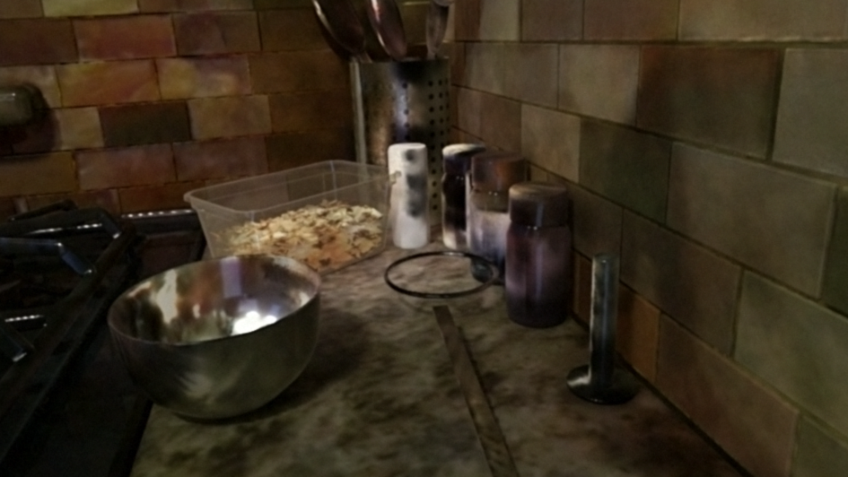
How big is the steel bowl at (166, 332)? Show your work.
Actual size ≈ 10.9 cm
Opposite edges: (123, 368), (320, 303)
Apparent size = √((320 - 123)² + (368 - 303)²) = 207 px
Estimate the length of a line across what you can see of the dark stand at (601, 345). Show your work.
Actual size ≈ 8.6 cm
Opposite edges: (601, 252), (601, 405)
Apparent size = 405 - 252 = 153 px
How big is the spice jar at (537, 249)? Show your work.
Actual size ≈ 10.4 cm
Opposite edges: (537, 181), (537, 327)
Apparent size = 327 - 181 = 146 px
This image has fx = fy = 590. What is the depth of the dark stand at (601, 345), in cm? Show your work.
Distance from the camera = focal length × actual size / apparent size = 590 × 8.6 / 153 = 33.2 cm
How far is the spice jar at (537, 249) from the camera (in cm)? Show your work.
Distance from the camera = focal length × actual size / apparent size = 590 × 10.4 / 146 = 42.0 cm
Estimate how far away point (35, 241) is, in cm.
46.8
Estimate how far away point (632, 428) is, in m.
0.314
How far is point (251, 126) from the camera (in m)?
0.718
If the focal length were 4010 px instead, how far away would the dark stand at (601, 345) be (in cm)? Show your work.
Distance from the camera = focal length × actual size / apparent size = 4010 × 8.6 / 153 = 225.4 cm
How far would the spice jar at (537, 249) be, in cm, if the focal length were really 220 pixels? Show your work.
Distance from the camera = focal length × actual size / apparent size = 220 × 10.4 / 146 = 15.7 cm
